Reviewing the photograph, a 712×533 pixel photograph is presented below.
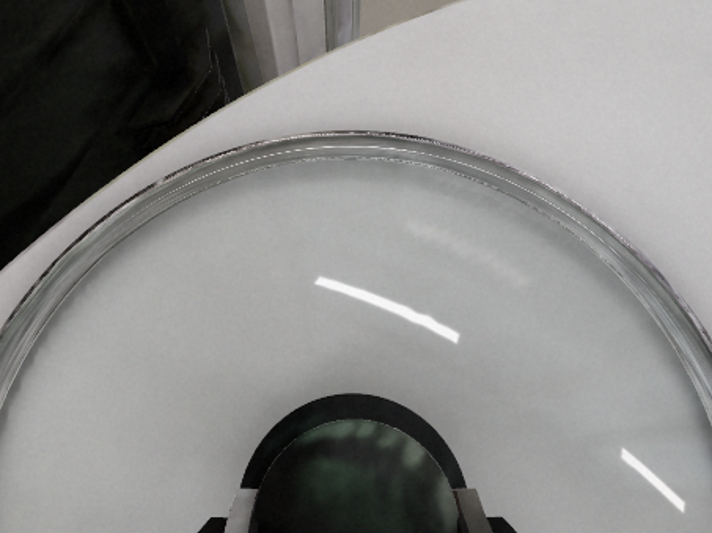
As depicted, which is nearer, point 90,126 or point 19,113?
point 19,113

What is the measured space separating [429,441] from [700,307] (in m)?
0.12

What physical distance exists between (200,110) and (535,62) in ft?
1.13

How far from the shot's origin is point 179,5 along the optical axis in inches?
17.26

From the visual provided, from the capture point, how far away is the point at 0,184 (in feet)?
1.11

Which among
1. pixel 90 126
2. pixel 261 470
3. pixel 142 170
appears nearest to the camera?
pixel 261 470

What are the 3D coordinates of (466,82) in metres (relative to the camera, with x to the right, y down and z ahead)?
(0.044, -0.073, 0.216)

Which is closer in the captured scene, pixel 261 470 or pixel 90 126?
pixel 261 470

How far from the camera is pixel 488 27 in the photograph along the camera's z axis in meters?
0.22

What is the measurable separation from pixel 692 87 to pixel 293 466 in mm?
213

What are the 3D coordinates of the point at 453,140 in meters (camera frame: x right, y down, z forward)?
(0.037, -0.048, 0.208)

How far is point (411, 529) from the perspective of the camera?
0.11 metres

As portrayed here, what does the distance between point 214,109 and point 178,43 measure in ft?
0.31

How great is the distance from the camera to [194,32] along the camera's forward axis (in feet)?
1.54

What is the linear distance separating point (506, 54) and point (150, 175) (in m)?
0.15

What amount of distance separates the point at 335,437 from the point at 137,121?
0.40 meters

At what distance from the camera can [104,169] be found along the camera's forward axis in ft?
1.41

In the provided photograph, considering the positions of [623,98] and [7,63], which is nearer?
[623,98]

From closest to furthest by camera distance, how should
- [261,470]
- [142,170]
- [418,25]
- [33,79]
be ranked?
[261,470]
[142,170]
[418,25]
[33,79]

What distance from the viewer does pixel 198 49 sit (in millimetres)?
465

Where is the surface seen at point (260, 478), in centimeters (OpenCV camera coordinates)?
(-2.4, 5.4, 13.2)

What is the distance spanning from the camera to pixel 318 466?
11.2 cm

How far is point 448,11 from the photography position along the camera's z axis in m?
0.23
